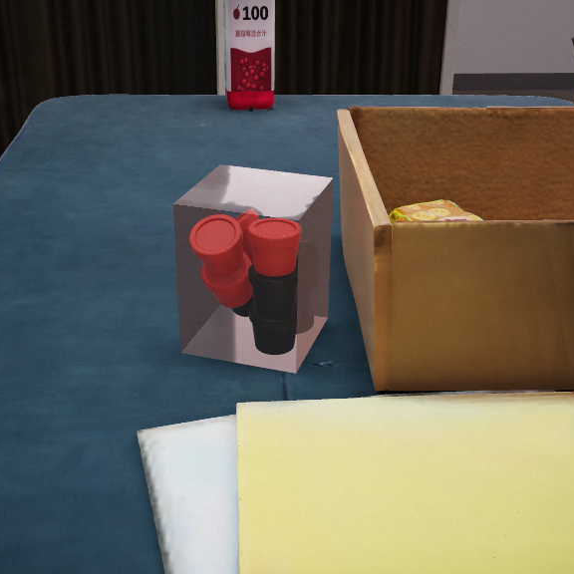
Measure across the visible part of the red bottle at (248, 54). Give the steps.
Real size: about 6.1 cm
Edge pixels: (224, 54), (274, 54)
Size in pixels = 274 - 224 = 50 px
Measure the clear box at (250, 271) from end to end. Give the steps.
Real size: about 13.0 cm
Edge pixels: (247, 364), (254, 168)
Size in pixels = sqrt((254 - 247)^2 + (364 - 168)^2) = 196 px
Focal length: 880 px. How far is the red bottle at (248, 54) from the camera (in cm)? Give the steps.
Distance = focal length * real size / size in pixels = 880 * 6.1 / 50 = 107.4 cm
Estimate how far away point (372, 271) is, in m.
0.514
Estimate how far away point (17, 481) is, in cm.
46.2
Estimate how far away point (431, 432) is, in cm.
49.2
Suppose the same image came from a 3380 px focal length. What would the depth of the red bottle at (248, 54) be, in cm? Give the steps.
Distance = focal length * real size / size in pixels = 3380 * 6.1 / 50 = 412.4 cm
